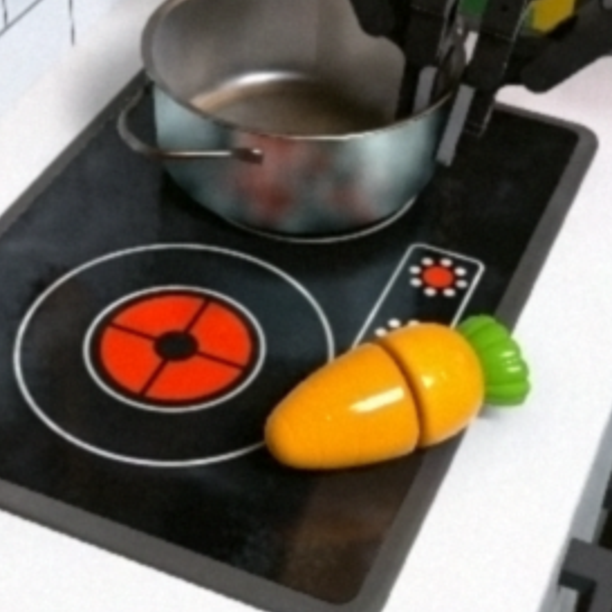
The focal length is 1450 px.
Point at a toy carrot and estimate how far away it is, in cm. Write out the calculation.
Pixel: (353, 429)
Opposite edges: (272, 454), (407, 387)
Size in the image = sqrt((407 - 272)^2 + (454 - 387)^2) = 151 px
Physical size ≈ 4.5 cm
Distance = focal length * physical size / size in the image = 1450 * 4.5 / 151 = 43.2 cm
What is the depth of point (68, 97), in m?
0.609
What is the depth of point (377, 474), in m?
0.454
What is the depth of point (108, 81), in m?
0.620
